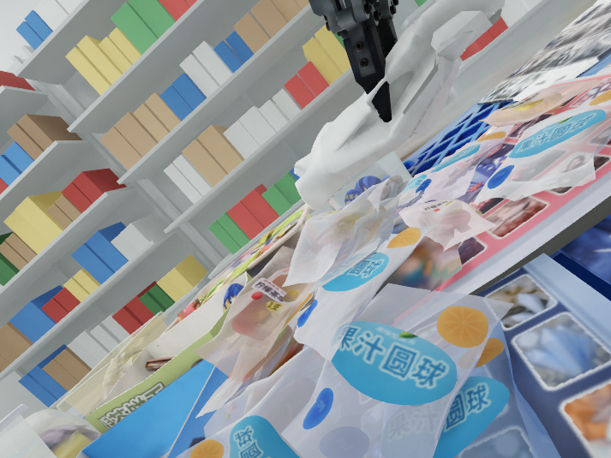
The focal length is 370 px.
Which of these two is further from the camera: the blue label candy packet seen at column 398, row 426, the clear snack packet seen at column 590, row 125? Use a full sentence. In terms of distance to the camera, between the blue label candy packet seen at column 398, row 426 and the clear snack packet seen at column 590, row 125 the larger belongs to the clear snack packet.
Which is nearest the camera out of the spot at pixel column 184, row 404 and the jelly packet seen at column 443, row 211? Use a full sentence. Of the spot at pixel column 184, row 404 and the jelly packet seen at column 443, row 211, nearest the camera position is the jelly packet seen at column 443, row 211.
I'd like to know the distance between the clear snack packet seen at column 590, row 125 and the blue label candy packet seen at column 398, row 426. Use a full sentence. Measured point to point, the clear snack packet seen at column 590, row 125 and the blue label candy packet seen at column 398, row 426 are 20.4 centimeters apart.
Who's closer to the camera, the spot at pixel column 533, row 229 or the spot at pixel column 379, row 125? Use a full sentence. Between the spot at pixel column 533, row 229 and the spot at pixel column 379, row 125, the lens is nearest to the spot at pixel column 533, row 229.
